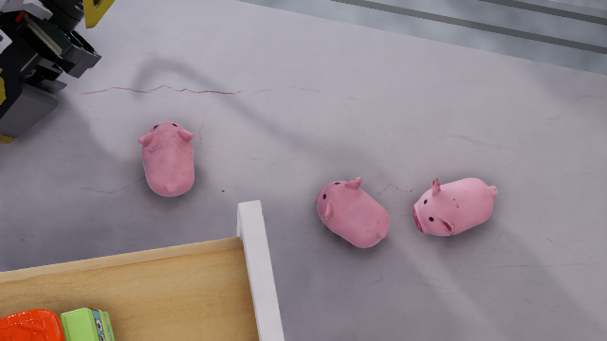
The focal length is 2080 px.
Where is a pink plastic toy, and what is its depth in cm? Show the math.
Position in the image: (372, 223)
Edges: (329, 182), (375, 244)
Apparent span = √((375 − 329)² + (244 − 182)²) = 77 px
Actual span ≈ 4.6 cm
Depth = focal length × actual span / apparent span = 2080 × 4.6 / 77 = 124.3 cm
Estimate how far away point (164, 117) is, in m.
1.287
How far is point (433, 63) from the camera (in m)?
1.307
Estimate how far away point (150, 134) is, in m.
1.251
